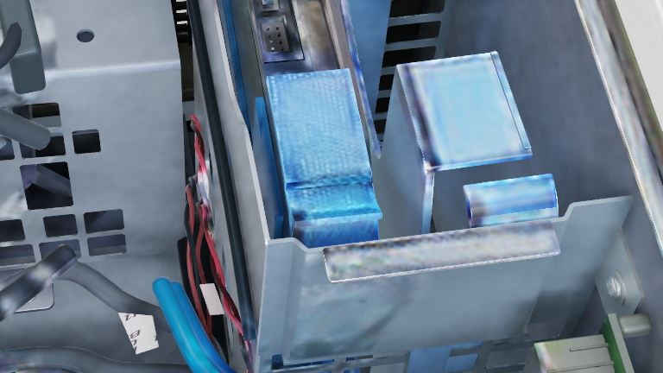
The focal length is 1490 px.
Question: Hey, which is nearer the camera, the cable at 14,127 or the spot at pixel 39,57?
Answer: The spot at pixel 39,57

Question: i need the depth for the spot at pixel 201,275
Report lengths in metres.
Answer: 0.351 m

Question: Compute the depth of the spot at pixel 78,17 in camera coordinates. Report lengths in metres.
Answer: 0.369 m

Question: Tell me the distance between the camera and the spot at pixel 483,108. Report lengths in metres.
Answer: 0.290 m

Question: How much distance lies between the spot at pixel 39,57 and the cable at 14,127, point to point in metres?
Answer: 0.107 m

